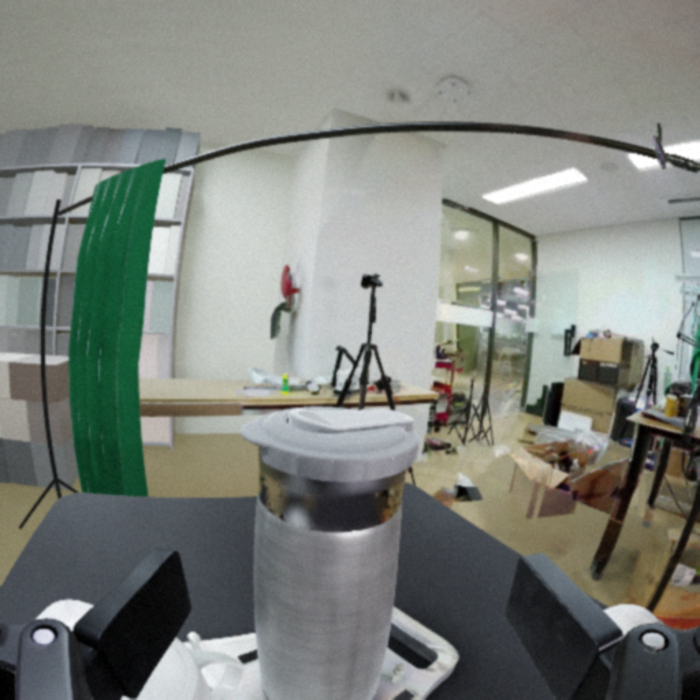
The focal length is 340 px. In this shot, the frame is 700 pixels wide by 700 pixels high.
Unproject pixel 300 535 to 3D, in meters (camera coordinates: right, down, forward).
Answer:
(-0.023, 0.084, 0.139)

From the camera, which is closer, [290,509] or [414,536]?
[290,509]

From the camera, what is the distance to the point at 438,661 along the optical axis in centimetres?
21.1

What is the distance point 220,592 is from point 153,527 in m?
0.172

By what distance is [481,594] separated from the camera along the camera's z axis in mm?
325

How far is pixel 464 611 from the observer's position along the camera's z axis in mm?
296

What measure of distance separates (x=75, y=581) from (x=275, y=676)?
0.290 m

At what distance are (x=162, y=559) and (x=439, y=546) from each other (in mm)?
481

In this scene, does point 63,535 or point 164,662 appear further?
point 63,535

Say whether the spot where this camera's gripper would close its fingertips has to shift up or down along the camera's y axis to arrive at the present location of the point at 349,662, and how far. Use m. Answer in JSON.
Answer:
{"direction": "down", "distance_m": 0.120}

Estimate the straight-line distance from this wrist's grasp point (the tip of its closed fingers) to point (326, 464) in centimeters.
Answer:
5.3

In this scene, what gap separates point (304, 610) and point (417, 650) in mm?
209

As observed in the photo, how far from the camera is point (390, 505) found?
15.1 centimetres

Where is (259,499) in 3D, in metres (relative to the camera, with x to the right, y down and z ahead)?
(-0.047, 0.078, 0.162)

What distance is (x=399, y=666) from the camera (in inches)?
7.49

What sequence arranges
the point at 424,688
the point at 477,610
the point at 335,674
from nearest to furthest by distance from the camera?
1. the point at 335,674
2. the point at 424,688
3. the point at 477,610

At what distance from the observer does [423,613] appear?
29.9 centimetres

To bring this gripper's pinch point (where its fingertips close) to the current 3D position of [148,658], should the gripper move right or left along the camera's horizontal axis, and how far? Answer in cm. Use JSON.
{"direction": "left", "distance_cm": 4.2}

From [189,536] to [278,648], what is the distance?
330 millimetres

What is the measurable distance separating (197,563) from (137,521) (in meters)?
0.139

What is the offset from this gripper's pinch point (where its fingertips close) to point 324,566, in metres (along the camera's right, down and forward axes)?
(-0.011, 0.039, 0.055)

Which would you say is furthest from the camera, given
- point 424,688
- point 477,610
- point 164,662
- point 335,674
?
point 477,610

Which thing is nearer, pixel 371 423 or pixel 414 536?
pixel 371 423

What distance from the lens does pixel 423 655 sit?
23.3cm

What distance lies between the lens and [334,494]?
0.137 meters

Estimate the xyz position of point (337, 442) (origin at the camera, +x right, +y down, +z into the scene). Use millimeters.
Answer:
(-5, 39, 141)

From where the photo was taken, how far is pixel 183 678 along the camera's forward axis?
90 millimetres
